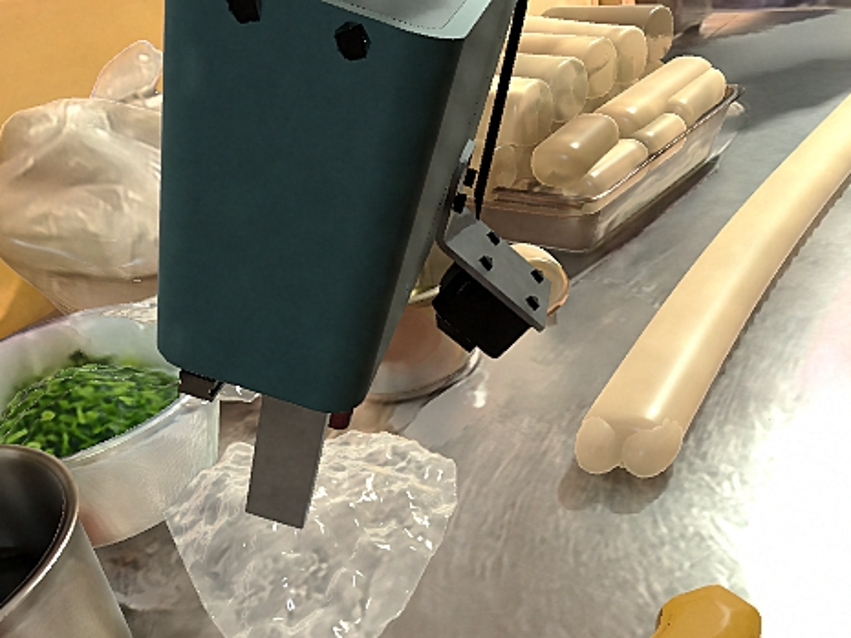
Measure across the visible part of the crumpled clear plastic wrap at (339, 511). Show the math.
Actual size ≈ 15.2 cm
Edges: (209, 615), (422, 446)
Size in the image = √((422 - 209)² + (615 - 446)²) = 272 px
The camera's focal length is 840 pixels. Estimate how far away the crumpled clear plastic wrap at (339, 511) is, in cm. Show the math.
Depth = focal length × actual size / size in the image = 840 × 15.2 / 272 = 46.9 cm
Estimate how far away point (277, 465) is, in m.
0.24
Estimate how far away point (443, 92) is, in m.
0.13
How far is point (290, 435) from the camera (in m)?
0.23
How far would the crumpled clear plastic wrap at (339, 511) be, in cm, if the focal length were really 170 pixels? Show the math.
Depth = focal length × actual size / size in the image = 170 × 15.2 / 272 = 9.5 cm
